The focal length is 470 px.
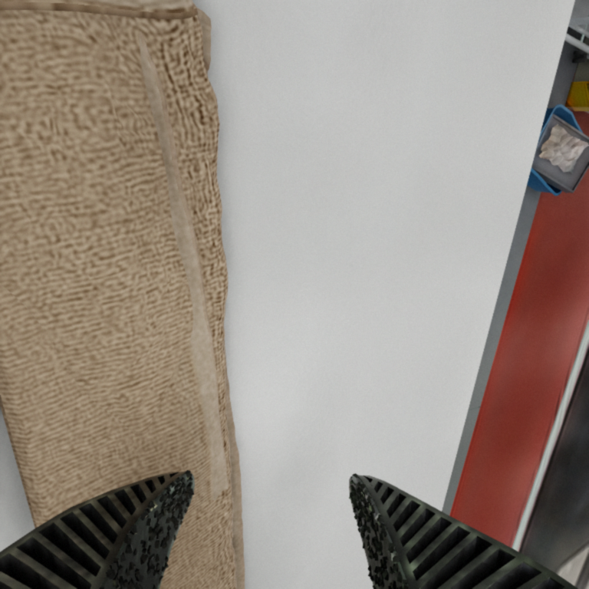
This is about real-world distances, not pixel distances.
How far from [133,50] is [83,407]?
120 mm

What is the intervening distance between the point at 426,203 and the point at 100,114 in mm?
180

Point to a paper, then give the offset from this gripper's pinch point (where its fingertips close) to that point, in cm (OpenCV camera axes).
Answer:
[562, 144], offset (92.4, -55.6, 148.8)

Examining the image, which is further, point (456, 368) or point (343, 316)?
point (456, 368)

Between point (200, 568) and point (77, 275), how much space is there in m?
0.157

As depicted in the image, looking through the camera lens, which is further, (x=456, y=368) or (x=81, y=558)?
(x=456, y=368)

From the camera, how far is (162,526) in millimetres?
97

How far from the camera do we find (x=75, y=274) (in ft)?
0.498

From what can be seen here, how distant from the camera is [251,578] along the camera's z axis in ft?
0.908

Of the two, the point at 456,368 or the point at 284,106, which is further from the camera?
the point at 456,368

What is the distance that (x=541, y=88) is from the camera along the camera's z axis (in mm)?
288

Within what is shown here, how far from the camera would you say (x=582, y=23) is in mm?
1290

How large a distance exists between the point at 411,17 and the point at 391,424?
23.3 centimetres

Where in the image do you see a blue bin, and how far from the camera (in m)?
(571, 120), 1.577 m

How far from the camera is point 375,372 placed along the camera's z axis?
11.13 inches

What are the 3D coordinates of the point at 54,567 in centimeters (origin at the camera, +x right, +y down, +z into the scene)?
(-4.2, 4.8, 8.2)

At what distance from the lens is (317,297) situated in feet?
0.782

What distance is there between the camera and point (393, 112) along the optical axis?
8.99 inches

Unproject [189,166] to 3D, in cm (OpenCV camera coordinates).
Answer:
(-3.7, -4.5, 16.3)
